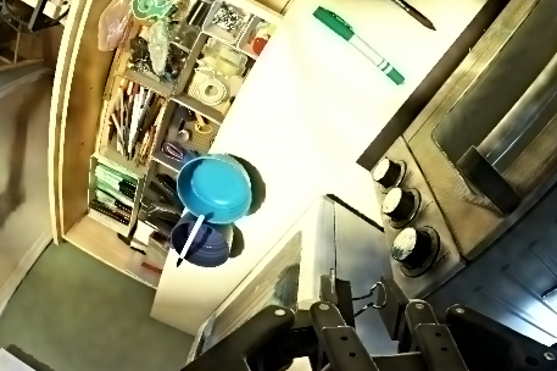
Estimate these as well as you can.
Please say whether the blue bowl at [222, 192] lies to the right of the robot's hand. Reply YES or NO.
NO.
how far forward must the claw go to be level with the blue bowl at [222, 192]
Approximately 302 millimetres.
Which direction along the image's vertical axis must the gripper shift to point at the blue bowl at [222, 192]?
Up, in the image.
